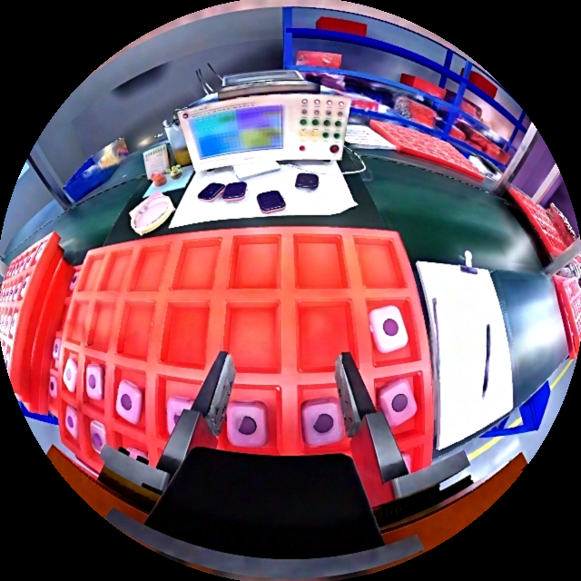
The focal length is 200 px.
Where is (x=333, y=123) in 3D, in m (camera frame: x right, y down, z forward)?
(0.073, -0.283, 0.256)

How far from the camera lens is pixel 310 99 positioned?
0.217 m

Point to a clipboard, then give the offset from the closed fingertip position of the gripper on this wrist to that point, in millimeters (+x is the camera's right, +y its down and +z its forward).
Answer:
(461, 336), offset (273, 34, 137)

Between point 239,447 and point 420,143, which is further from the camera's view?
point 420,143

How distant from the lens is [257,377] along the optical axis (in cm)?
16.4

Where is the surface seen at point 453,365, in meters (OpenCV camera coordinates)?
(0.239, 0.110, 0.216)

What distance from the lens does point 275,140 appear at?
0.284 meters

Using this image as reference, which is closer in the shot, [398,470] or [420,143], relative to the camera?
[398,470]

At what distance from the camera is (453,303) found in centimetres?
26.0

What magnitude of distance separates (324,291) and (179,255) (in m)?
0.174

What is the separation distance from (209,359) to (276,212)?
8.43 inches

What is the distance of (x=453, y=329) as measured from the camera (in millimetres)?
241

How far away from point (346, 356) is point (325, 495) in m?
0.083

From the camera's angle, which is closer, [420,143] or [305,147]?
[305,147]

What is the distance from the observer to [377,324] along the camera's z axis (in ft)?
0.603

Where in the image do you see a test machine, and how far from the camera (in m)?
(250, 124), 0.252 m

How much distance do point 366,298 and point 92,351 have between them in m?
0.337

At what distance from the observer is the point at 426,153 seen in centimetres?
50.7

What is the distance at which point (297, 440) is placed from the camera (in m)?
0.140

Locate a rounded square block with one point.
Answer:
(243, 425)
